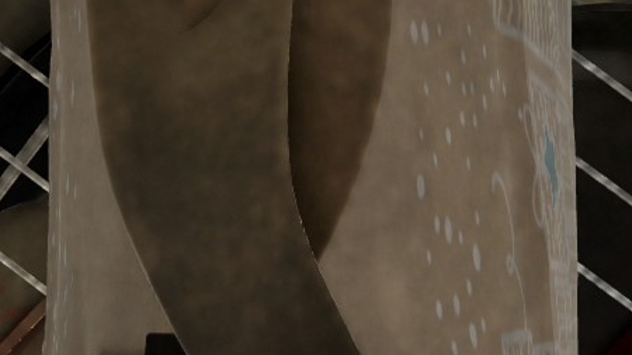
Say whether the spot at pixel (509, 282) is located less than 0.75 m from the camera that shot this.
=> Yes
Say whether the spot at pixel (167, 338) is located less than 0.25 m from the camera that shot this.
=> Yes
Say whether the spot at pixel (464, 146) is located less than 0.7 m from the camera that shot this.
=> Yes
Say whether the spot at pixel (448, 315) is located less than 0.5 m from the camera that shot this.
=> Yes
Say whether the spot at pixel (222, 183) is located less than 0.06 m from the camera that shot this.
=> No
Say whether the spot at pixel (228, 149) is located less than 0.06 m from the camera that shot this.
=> No
